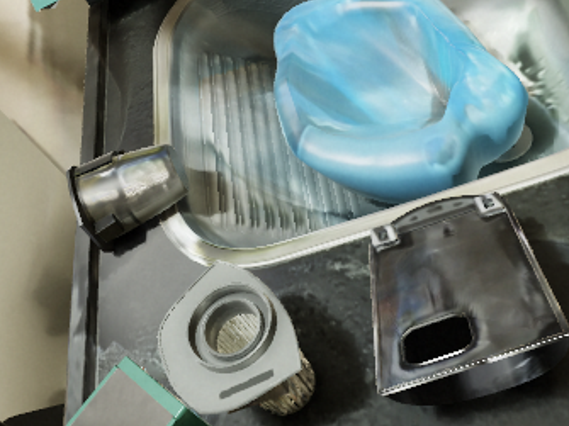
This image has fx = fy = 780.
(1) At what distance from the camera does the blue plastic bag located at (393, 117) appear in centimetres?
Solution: 84.1 cm
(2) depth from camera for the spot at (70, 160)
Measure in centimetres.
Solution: 141.4 cm
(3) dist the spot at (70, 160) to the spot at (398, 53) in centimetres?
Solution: 75.1 cm
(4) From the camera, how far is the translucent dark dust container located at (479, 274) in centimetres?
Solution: 48.9 cm
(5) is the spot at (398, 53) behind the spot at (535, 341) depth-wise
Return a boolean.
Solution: True
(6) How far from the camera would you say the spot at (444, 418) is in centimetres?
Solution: 52.7 cm
